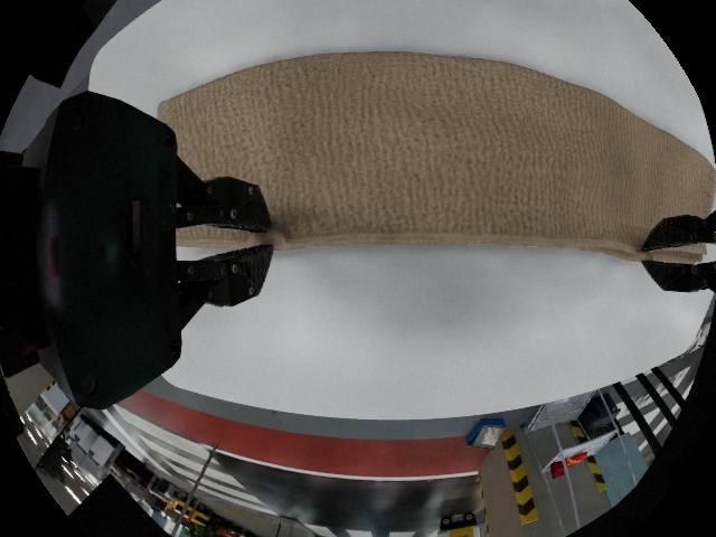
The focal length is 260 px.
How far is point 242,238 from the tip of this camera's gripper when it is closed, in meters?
0.027

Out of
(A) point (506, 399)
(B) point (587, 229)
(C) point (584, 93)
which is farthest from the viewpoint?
(A) point (506, 399)

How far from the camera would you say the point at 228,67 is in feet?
0.576

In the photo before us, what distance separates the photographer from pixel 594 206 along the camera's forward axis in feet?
0.587

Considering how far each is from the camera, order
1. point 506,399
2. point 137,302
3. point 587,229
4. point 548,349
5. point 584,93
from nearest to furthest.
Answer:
point 137,302
point 584,93
point 587,229
point 548,349
point 506,399

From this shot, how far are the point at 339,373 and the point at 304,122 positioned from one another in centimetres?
26.8

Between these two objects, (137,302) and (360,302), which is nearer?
(137,302)

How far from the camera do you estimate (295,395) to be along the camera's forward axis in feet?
1.074

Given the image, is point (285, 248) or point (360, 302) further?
point (360, 302)

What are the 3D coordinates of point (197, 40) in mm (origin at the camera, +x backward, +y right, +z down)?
(-161, -165, -235)

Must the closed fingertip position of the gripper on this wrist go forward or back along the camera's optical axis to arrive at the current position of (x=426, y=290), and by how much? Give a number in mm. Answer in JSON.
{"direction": "forward", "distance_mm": 43}

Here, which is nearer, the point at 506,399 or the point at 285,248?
the point at 285,248

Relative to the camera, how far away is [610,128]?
14.3cm

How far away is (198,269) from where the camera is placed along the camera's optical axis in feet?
0.331

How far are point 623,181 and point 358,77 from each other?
277 mm

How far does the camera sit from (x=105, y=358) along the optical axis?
0.135ft

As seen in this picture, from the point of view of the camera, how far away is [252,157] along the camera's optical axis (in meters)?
0.194

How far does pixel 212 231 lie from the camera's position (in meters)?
0.213

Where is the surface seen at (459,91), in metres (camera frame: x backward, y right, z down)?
(-0.164, 0.080, -0.140)

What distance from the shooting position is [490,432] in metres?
1.421

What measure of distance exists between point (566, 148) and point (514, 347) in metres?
0.221

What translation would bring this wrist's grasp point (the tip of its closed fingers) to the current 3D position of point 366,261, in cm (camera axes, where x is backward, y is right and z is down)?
(-3.8, 8.1, 1.7)

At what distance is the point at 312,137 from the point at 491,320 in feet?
0.804

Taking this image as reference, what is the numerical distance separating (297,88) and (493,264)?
230mm

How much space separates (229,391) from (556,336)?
0.467m

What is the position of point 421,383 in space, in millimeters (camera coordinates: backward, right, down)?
(-293, 77, 140)

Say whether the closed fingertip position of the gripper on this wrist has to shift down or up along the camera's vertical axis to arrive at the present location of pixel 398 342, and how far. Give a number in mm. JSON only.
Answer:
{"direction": "down", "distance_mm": 103}
